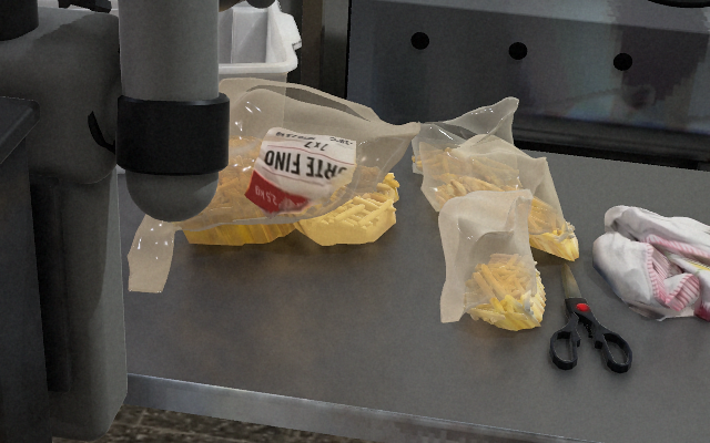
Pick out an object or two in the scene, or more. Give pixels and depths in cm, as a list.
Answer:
- black kitchen scissors (577,305): 149.8 cm
- white cloth (647,275): 151.5 cm

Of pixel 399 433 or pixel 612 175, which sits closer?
pixel 399 433

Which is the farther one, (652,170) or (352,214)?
(652,170)

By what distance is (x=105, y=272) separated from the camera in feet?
3.888

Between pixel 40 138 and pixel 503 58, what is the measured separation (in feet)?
5.014

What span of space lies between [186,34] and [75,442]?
66.34 inches

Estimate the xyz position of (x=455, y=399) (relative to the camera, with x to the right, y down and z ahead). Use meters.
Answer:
(0.105, 0.186, 1.352)

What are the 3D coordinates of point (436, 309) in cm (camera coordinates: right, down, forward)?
(9.4, 10.2, 149.7)

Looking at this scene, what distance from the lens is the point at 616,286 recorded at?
5.052 feet

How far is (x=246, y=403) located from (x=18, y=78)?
0.451 m

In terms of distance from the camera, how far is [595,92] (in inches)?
98.59

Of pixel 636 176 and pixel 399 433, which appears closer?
pixel 399 433

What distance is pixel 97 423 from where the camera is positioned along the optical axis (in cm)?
124.1

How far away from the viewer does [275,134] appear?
5.084ft

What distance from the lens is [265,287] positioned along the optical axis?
4.988ft

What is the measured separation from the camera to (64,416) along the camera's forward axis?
48.64 inches

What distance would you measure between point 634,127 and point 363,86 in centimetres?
53.8

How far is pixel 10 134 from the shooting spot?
1.003 meters
